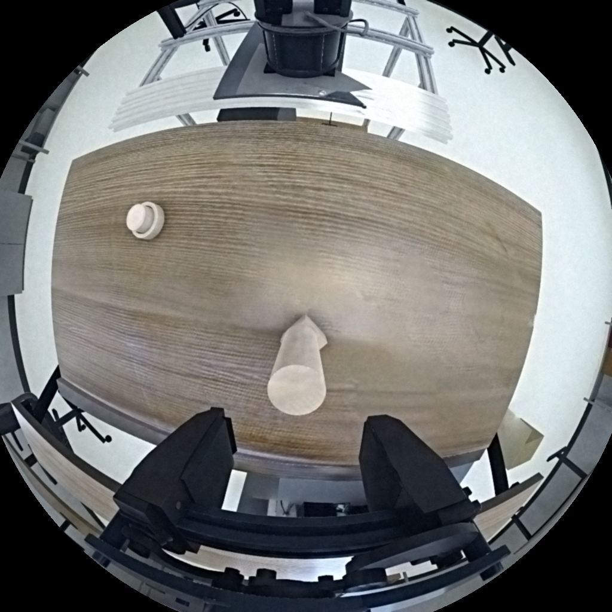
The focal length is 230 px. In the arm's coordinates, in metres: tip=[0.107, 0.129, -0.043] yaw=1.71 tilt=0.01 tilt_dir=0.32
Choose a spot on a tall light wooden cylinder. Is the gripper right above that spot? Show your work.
Tall light wooden cylinder: at (286, 383)
Where the gripper would land: (298, 399)
Offset right in the picture ≈ -0.006 m
Offset up in the picture ≈ 0.009 m
Picture right, in the arm's axes = (cos(yaw), sin(yaw)) = (cos(1.71), sin(1.71)) = (-0.139, 0.990)
Picture up, in the arm's axes = (-sin(yaw), cos(yaw)) = (-0.990, -0.139)
Move = offset right * picture right + offset up * picture up = -0.006 * (-0.139, 0.990) + 0.009 * (-0.990, -0.139) = (-0.008, -0.007) m
Target = tip + move = (0.107, 0.129) + (-0.008, -0.007) = (0.099, 0.122) m
Distance to move = sqrt((-0.008)^2 + (-0.007)^2) = 0.011 m
Lined up (within 0.02 m)? 0.011 < 0.02, so yes
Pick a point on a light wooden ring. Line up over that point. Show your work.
Light wooden ring: at (158, 220)
Where the gripper would land: (298, 399)
Offset right in the picture ≈ -0.154 m
Offset up in the picture ≈ 0.125 m
Picture right, in the arm's axes = (cos(yaw), sin(yaw)) = (cos(1.71), sin(1.71)) = (-0.139, 0.990)
Picture up, in the arm's axes = (-sin(yaw), cos(yaw)) = (-0.990, -0.139)
Move = offset right * picture right + offset up * picture up = -0.154 * (-0.139, 0.990) + 0.125 * (-0.990, -0.139) = (-0.102, -0.170) m
Target = tip + move = (0.107, 0.129) + (-0.102, -0.170) = (0.005, -0.041) m
Distance to move = sqrt((-0.102)^2 + (-0.170)^2) = 0.198 m
Already lined up (within 0.02 m)? 0.198 >= 0.02, so no
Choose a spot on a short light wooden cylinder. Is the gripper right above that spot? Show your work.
Short light wooden cylinder: at (137, 215)
Where the gripper would land: (298, 399)
Offset right in the picture ≈ -0.171 m
Offset up in the picture ≈ 0.130 m
Picture right, in the arm's axes = (cos(yaw), sin(yaw)) = (cos(1.71), sin(1.71)) = (-0.139, 0.990)
Picture up, in the arm's axes = (-sin(yaw), cos(yaw)) = (-0.990, -0.139)
Move = offset right * picture right + offset up * picture up = -0.171 * (-0.139, 0.990) + 0.130 * (-0.990, -0.139) = (-0.105, -0.187) m
Target = tip + move = (0.107, 0.129) + (-0.105, -0.187) = (0.002, -0.058) m
Distance to move = sqrt((-0.105)^2 + (-0.187)^2) = 0.214 m
Lined up (within 0.02 m)? 0.214 >= 0.02, so no
